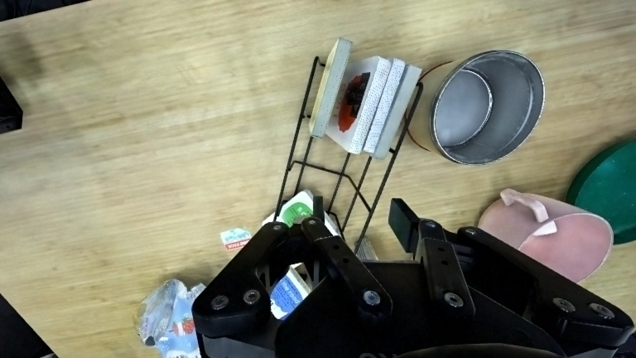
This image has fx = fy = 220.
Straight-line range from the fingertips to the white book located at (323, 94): 104 mm.
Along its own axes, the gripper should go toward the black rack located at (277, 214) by 84 mm to the left and 65 mm down.
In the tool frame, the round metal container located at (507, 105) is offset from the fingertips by 195 mm to the right, 74 mm up and 123 mm forward.
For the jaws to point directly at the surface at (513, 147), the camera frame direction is up.
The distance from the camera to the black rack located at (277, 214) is 297 mm.
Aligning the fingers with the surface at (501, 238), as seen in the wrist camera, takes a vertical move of 102 mm down.
